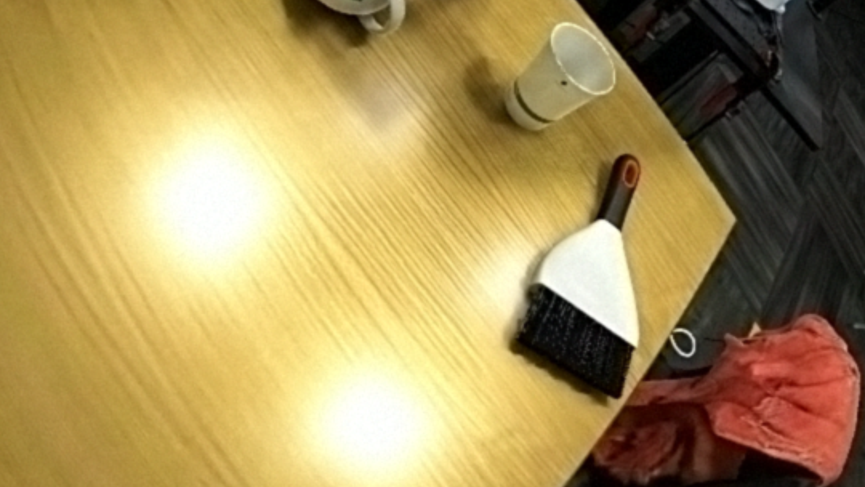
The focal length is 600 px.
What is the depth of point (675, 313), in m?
0.650
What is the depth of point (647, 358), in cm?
60.3
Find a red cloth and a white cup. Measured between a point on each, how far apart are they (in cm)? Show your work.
Red cloth: at (792, 393), depth ≈ 63.2 cm
White cup: at (571, 52), depth ≈ 64.8 cm
Offset in the image plane ≈ 54.9 cm
Depth offset = 64.8 - 63.2 = 1.6 cm
Distance = √(offset in the image plane² + depth offset²) = √(54.9² + 1.6²) = 54.9 cm
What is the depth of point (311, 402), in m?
0.442
